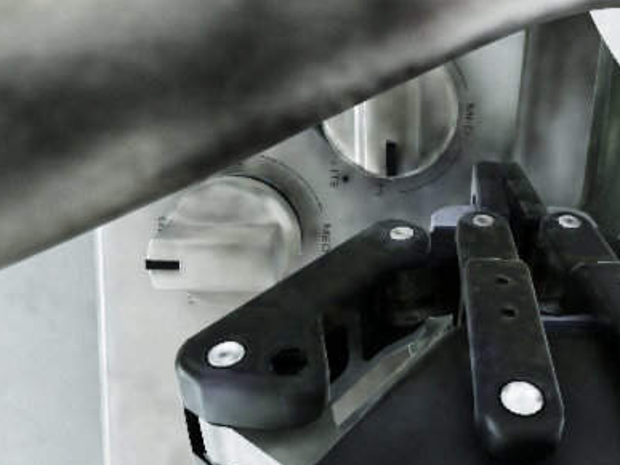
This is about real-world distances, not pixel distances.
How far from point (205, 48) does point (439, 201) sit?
0.155 metres

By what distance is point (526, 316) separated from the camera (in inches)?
3.39

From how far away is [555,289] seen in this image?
0.404 ft

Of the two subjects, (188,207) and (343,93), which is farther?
(188,207)

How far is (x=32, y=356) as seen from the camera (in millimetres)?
235

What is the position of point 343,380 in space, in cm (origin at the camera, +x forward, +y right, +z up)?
(11.4, 0.7, -3.0)

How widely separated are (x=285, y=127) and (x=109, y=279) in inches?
7.00

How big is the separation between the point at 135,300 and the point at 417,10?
0.186 m

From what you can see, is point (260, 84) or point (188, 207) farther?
point (188, 207)

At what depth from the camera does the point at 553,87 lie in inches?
8.60

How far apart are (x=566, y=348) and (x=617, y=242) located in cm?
4.7

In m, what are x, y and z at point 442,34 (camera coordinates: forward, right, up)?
(0.054, 0.013, 0.020)

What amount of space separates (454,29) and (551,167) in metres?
0.194

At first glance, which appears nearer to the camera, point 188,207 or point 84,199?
point 84,199

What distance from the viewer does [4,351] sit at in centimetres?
23.5

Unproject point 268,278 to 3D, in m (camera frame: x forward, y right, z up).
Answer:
(0.169, -0.011, -0.013)

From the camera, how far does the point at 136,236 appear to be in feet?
0.699

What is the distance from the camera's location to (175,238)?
0.171 m

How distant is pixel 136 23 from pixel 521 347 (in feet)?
0.212

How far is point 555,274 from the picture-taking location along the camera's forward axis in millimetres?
121

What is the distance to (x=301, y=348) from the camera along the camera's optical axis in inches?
3.59
